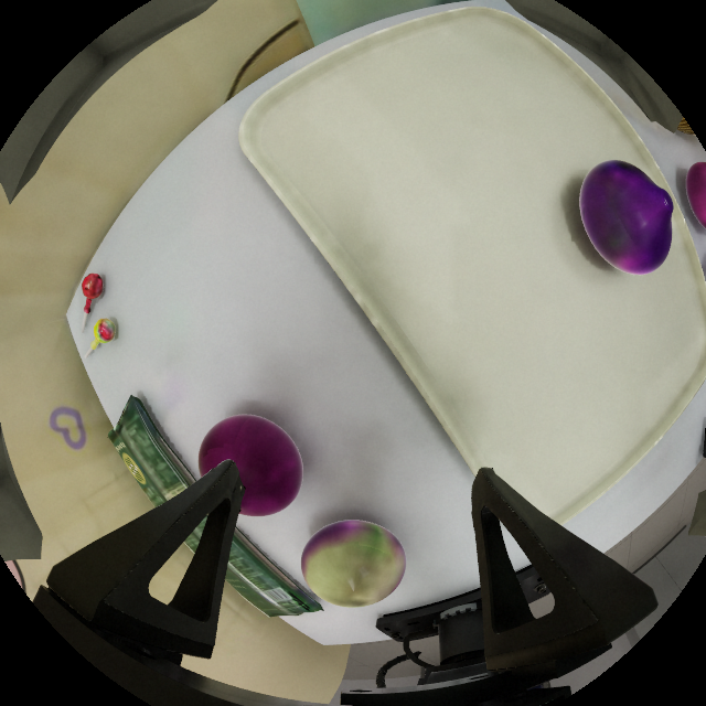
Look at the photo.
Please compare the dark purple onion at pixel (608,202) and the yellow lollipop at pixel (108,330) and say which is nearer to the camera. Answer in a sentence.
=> It's the dark purple onion.
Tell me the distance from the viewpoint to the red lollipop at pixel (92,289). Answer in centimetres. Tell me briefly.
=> About 18.7 centimetres.
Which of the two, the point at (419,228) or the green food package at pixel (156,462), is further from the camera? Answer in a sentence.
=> The farther one is the green food package at pixel (156,462).
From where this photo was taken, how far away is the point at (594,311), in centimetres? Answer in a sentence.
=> Its depth is about 14.4 centimetres.
